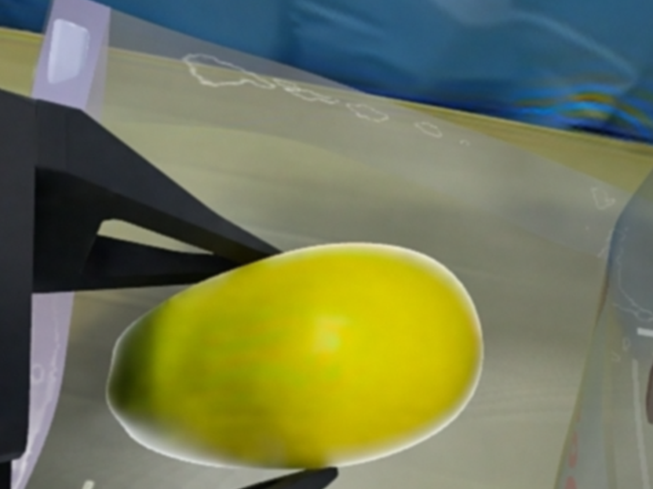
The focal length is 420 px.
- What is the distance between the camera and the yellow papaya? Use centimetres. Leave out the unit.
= 10.5
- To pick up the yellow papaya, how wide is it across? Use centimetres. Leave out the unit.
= 6.0
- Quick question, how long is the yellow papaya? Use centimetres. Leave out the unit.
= 10.4
